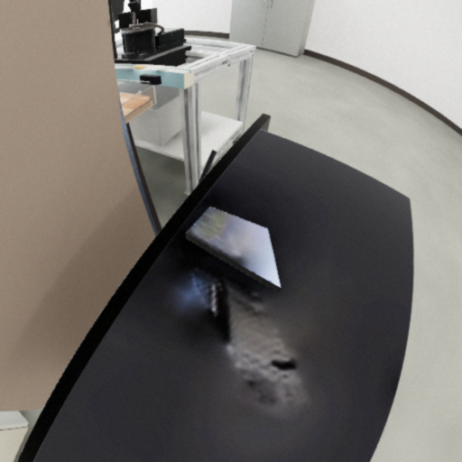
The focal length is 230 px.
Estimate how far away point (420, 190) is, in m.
1.077
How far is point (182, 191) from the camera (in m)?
0.904
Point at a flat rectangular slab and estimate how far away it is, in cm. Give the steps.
Pixel: (213, 233)
Edges: (231, 265), (255, 223)
Size in pixels = sqrt((255 - 231)^2 + (265 - 223)^2) = 48 px
Physical size: about 3.5 cm
Depth = focal length * physical size / size in pixels = 230 * 3.5 / 48 = 16.8 cm
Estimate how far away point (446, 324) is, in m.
0.633
